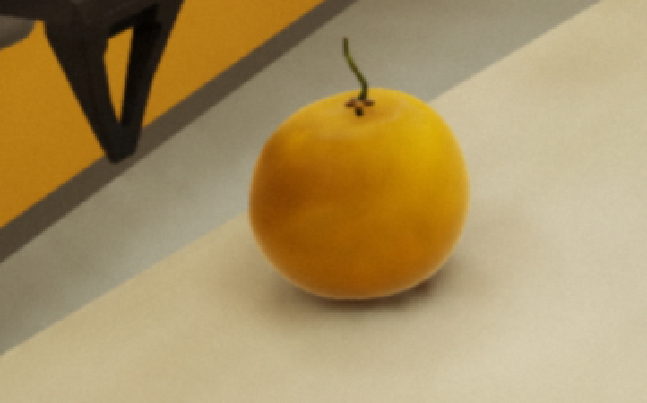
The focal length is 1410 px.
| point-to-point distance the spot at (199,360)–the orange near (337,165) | 77 millimeters |
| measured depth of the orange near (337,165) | 451 millimeters |
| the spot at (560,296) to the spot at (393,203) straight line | 67 millimeters |
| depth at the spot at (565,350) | 440 millimeters |
